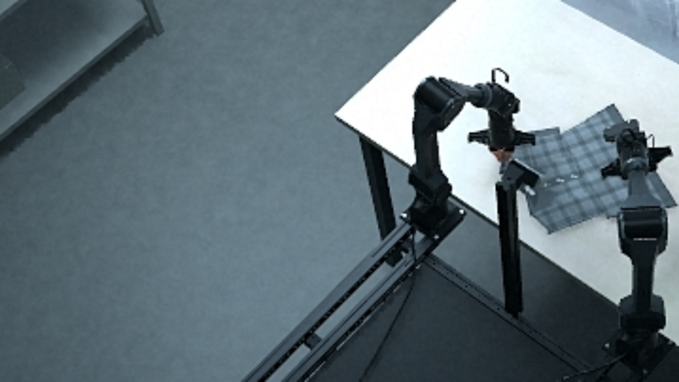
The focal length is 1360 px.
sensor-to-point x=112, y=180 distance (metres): 4.49
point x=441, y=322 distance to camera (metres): 3.18
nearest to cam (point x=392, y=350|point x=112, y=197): point x=392, y=350
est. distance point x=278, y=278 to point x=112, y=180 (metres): 0.70
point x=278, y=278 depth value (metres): 4.18
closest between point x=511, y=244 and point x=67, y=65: point x=511, y=244
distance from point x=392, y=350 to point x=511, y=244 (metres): 0.44
